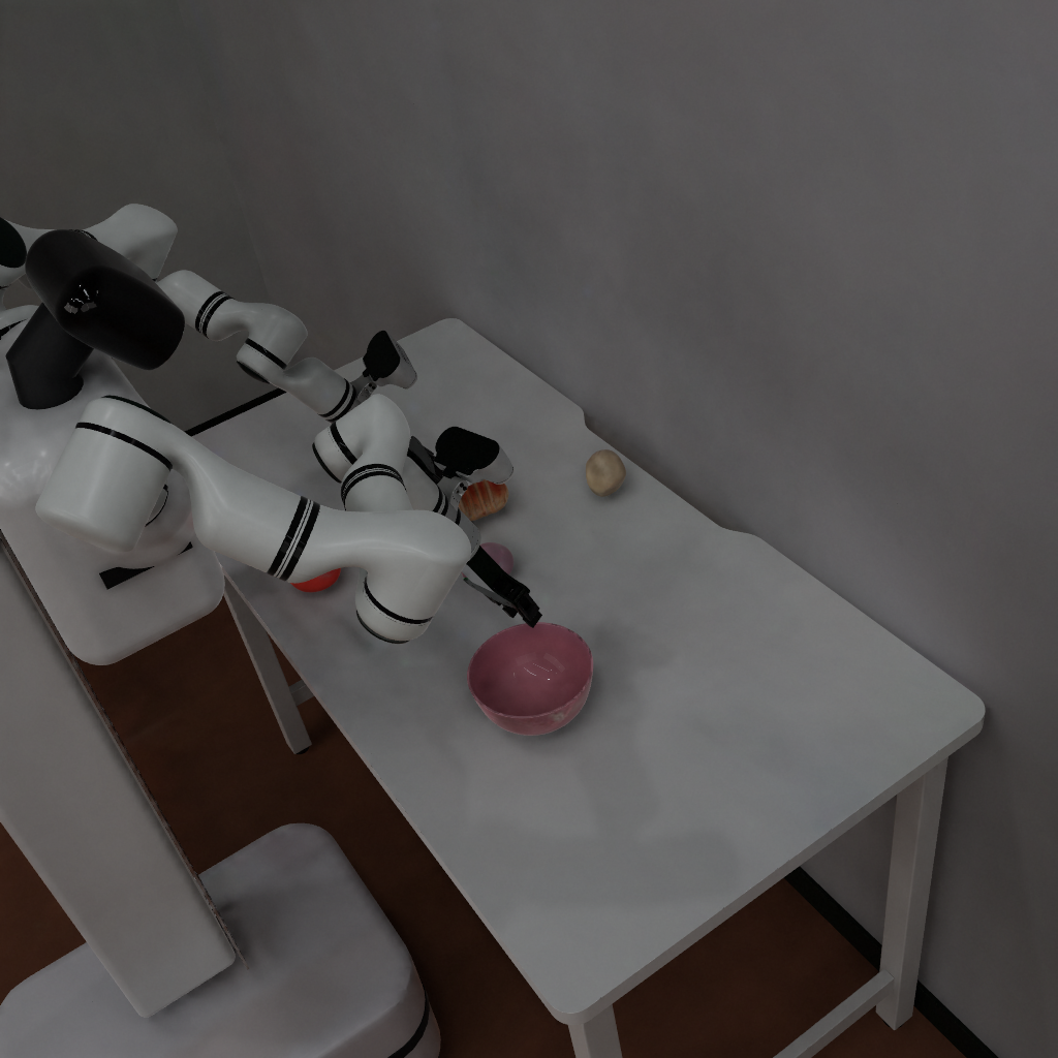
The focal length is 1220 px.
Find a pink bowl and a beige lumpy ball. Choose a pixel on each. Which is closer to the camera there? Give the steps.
Pink bowl: pixel (529, 659), depth ≈ 149.3 cm
Beige lumpy ball: pixel (610, 468), depth ≈ 171.8 cm
Depths: 149.3 < 171.8
Closer: pink bowl
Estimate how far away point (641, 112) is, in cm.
142.1
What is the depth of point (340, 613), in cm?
164.2
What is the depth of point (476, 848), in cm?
133.1
